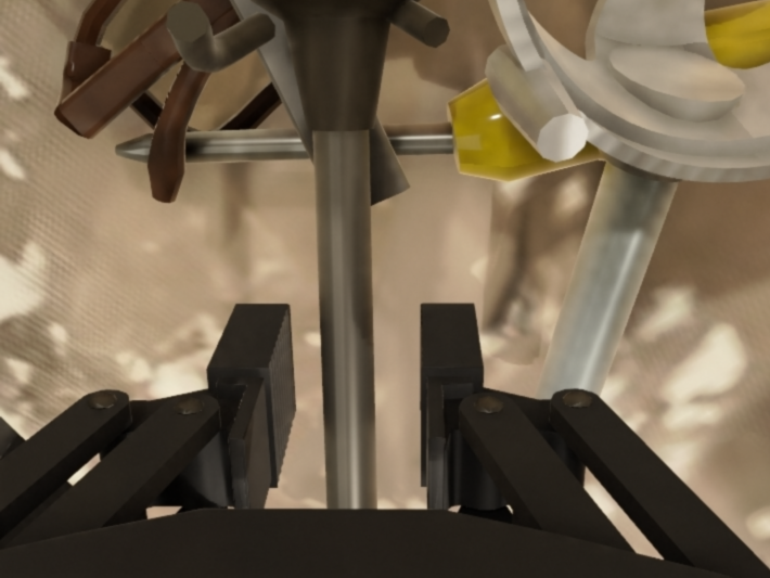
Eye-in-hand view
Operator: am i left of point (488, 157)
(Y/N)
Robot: Y
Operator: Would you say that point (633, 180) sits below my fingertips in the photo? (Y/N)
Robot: N
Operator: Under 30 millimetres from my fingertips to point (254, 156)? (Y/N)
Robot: N
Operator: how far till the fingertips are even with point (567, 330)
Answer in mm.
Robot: 19 millimetres
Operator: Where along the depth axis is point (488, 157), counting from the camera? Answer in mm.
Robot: 143 millimetres
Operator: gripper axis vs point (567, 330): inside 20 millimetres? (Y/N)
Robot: N
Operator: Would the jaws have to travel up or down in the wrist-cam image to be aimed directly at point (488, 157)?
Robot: up
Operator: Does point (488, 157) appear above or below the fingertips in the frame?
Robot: above
